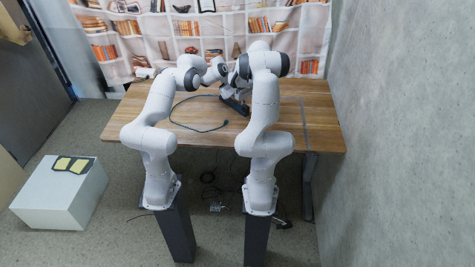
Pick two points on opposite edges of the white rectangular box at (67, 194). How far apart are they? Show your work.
Actual size: about 55.5 cm
Edges: (33, 171), (92, 212)
Apparent size = sqrt((92 - 33)^2 + (212 - 171)^2) = 72 px
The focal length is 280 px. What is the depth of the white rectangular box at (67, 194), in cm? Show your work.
Distance = focal length * actual size / apparent size = 280 * 55.5 / 72 = 215.8 cm
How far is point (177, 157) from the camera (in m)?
2.73
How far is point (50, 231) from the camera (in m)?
2.20
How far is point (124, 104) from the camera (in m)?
1.93
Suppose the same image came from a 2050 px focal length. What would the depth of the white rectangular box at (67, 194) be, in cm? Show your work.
Distance = focal length * actual size / apparent size = 2050 * 55.5 / 72 = 1580.2 cm
